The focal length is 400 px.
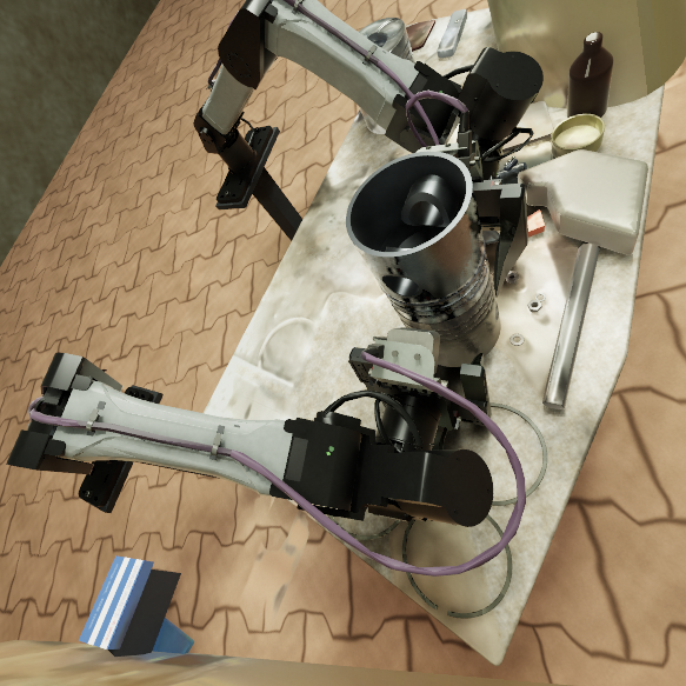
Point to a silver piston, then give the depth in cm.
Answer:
(444, 279), 34.4 cm

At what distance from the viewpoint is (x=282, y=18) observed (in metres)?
0.461

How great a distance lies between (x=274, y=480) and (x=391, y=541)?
0.214 m

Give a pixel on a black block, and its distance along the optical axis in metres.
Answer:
(134,639), 0.931 metres

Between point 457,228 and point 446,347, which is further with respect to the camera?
point 446,347

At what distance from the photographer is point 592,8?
53.1 cm

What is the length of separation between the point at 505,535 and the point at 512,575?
6.12 inches

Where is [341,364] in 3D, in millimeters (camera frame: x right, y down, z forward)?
(-2, 31, 578)

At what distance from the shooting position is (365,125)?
779 mm

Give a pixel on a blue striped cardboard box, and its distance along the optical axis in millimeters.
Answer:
[113, 604], 924 millimeters

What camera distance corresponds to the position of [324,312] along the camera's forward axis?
631mm

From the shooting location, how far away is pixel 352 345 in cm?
58.4

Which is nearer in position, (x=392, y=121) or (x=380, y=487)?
(x=380, y=487)

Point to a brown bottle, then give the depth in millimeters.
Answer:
[590, 72], 512 millimeters

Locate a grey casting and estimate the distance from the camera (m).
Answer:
(605,181), 0.478 m

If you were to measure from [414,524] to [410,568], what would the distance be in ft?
0.509

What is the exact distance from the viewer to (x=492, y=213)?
469 millimetres

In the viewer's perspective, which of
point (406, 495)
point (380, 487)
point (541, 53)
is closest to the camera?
point (406, 495)

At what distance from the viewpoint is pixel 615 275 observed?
47.3 centimetres

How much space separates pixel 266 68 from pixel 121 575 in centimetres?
111.7

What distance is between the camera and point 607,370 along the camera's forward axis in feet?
1.428

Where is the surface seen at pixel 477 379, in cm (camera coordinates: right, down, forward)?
(12.3, 3.4, 37.0)

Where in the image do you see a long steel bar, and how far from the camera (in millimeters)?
[579, 301], 456 millimeters
